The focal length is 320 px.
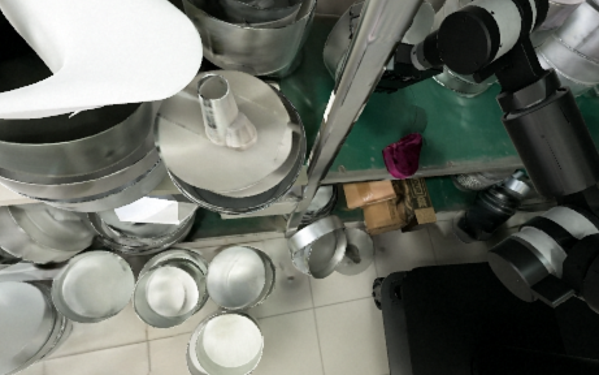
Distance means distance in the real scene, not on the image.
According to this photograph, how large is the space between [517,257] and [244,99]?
43.4 centimetres

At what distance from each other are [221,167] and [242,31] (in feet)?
0.674

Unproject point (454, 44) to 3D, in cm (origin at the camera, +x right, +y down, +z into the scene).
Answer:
(16.6, -15.2, 33.5)

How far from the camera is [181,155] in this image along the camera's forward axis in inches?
19.15

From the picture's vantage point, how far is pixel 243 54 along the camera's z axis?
539 mm

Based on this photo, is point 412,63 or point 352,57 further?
point 412,63

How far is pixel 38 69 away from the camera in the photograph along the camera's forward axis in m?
0.515

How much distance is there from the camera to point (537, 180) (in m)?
0.362

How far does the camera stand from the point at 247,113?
0.512 m

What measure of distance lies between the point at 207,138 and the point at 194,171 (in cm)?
5.3

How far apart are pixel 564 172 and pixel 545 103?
0.261ft

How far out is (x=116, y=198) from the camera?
558 millimetres

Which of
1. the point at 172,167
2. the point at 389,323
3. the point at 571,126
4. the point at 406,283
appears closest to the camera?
the point at 571,126

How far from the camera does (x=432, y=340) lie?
37.13 inches

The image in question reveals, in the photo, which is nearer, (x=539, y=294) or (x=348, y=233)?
(x=539, y=294)

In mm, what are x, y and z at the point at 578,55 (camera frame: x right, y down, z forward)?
(659, -312, 712)

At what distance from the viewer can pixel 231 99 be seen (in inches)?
16.30
